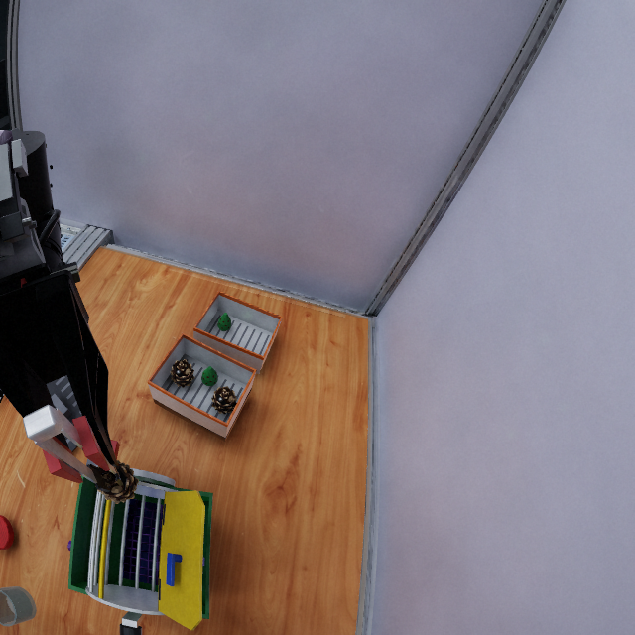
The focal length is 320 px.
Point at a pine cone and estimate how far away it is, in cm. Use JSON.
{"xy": [224, 393], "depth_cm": 46.5}
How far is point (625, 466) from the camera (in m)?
0.143
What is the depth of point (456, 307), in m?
0.467
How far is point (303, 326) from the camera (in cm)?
71.2
